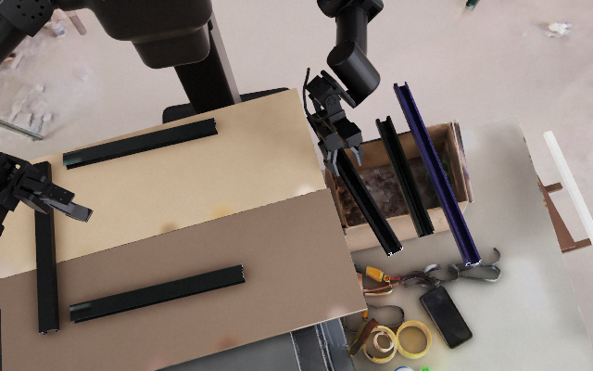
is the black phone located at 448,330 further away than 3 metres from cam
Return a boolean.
False
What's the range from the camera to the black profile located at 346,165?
It's roughly 1.46 metres from the lens.
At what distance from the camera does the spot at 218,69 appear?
Approximately 1.81 metres.
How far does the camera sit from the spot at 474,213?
It's roughly 1.57 metres from the lens.
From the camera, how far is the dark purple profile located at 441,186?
I'd say 1.41 metres.
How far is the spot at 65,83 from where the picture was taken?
Maybe 2.80 metres.
